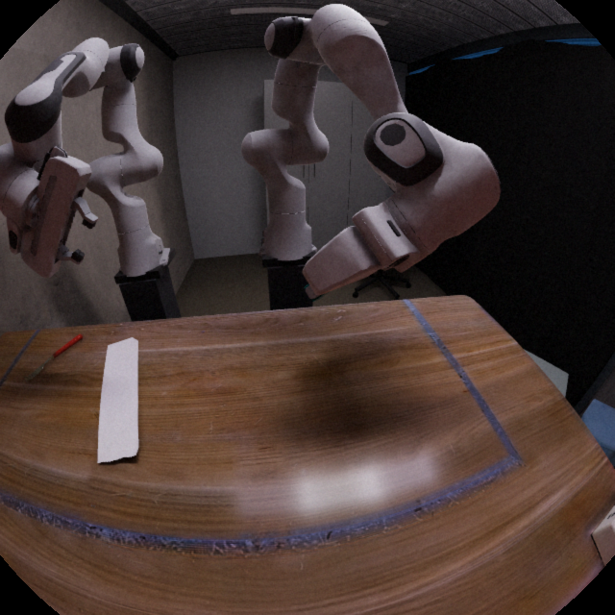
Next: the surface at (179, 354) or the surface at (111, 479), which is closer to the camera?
The surface at (111, 479) sits closer.
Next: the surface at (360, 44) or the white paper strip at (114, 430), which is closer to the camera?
The surface at (360, 44) sits closer.
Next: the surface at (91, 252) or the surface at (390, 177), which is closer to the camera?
The surface at (390, 177) sits closer.
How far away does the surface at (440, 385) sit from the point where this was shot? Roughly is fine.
Depth: 17 inches.
